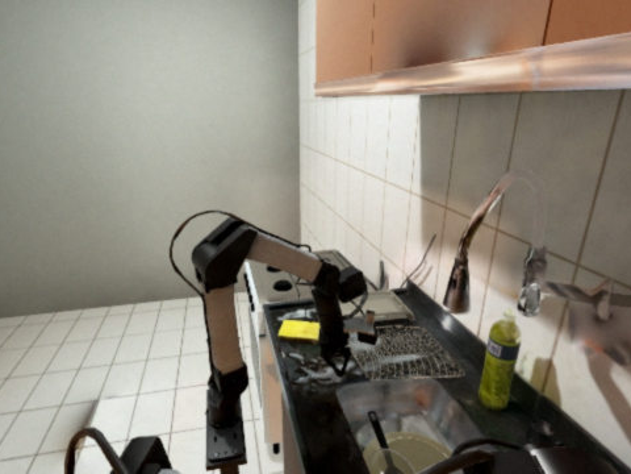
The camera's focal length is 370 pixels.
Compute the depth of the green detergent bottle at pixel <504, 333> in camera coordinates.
about 805mm
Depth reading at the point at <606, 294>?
about 629mm
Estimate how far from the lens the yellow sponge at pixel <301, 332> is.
about 1091mm
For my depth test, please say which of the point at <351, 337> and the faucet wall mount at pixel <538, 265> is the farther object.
the point at <351, 337>
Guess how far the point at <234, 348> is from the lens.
about 736mm
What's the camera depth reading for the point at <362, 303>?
about 849mm
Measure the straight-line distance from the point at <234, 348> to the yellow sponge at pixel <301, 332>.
about 379mm
